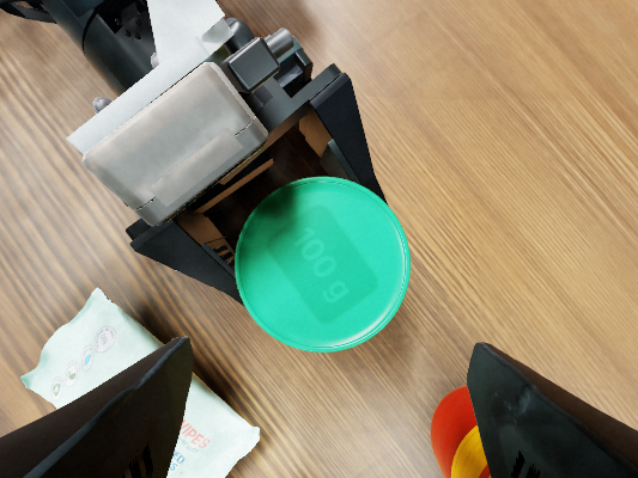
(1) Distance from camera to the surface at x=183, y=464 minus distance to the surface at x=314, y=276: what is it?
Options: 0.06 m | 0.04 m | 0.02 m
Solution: 0.06 m
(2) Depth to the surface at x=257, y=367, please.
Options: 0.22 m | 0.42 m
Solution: 0.22 m
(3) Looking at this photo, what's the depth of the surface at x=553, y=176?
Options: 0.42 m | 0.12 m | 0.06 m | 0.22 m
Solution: 0.22 m
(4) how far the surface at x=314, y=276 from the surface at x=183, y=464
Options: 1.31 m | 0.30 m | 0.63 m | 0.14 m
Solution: 0.14 m
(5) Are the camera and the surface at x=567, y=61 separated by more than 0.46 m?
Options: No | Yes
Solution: No
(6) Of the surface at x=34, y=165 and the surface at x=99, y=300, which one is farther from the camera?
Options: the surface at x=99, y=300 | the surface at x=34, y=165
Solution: the surface at x=34, y=165
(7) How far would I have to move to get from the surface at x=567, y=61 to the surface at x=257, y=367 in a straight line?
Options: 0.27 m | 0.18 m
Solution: 0.27 m
